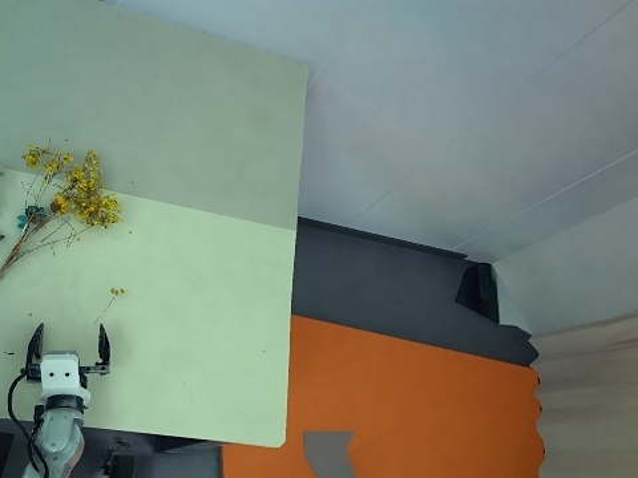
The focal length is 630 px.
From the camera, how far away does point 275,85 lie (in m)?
1.288

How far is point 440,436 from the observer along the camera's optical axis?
6.672 feet

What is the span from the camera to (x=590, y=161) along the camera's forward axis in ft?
5.458

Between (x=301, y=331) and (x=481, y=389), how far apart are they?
0.676 metres

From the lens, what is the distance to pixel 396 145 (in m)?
1.633

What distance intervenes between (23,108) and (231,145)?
0.372m

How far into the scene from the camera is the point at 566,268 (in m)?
2.117

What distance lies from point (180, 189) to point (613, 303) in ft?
4.948

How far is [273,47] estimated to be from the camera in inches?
51.11

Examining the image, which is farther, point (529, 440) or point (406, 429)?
point (529, 440)

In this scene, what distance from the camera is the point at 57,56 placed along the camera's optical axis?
1112 mm

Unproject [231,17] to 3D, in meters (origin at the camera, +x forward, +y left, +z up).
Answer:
(1.223, 0.170, 0.433)

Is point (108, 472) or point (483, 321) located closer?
point (108, 472)

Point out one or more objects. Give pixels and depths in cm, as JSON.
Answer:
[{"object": "flower bouquet", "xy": [57, 205], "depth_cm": 99.8}]

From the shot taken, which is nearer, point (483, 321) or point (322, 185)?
point (322, 185)

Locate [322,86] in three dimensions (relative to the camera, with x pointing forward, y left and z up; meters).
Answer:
(1.417, -0.007, 0.342)

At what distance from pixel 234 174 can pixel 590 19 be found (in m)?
0.721

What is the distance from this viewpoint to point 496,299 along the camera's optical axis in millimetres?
2331
